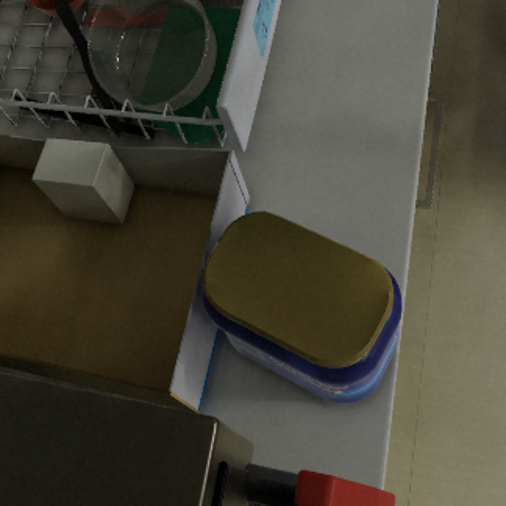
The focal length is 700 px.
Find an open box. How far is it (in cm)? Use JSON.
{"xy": [77, 280], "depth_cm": 79.1}
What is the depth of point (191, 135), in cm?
82.2
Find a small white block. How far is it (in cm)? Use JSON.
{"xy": [78, 183], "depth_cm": 71.9}
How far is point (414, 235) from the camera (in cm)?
159.1
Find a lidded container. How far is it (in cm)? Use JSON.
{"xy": [278, 264], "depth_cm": 58.7}
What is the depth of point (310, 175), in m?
0.780
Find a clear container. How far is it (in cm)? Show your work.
Pixel: (153, 33)
Edge pixels: (93, 74), (207, 17)
Size in the image = √((207 − 93)² + (74 − 17)²) = 127 px
Physical size ≈ 14.3 cm
Depth = focal length × physical size / size in the image = 700 × 14.3 / 127 = 78.8 cm
